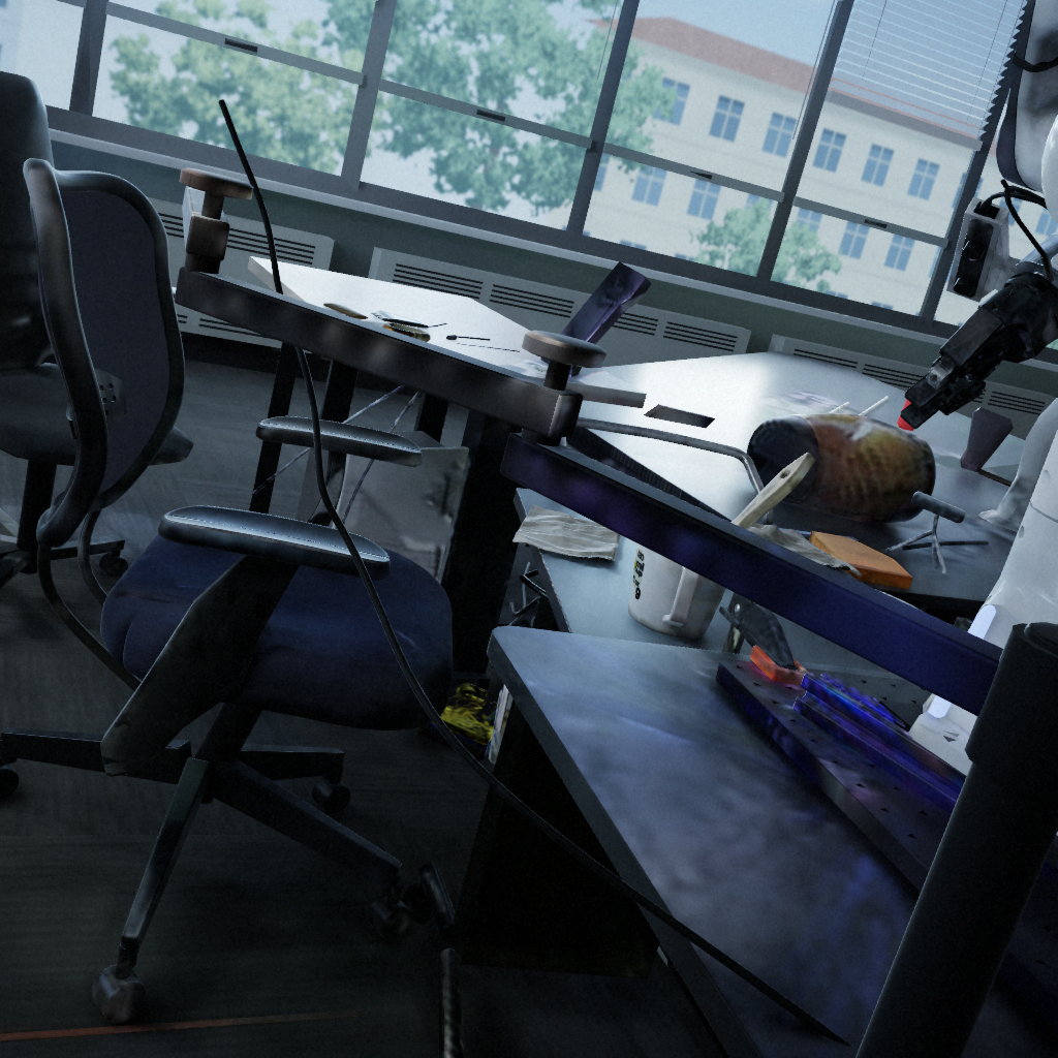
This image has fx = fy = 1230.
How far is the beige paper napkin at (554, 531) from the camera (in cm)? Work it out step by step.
Actual span: about 10.5 cm
Edges: (521, 523), (616, 548)
Apparent span = sqrt((616 - 521)^2 + (548 - 523)^2) = 98 px
Depth = focal length * actual span / apparent span = 1230 * 10.5 / 98 = 131.8 cm
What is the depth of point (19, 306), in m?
2.377
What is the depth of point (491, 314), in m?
2.740
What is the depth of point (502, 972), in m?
1.740
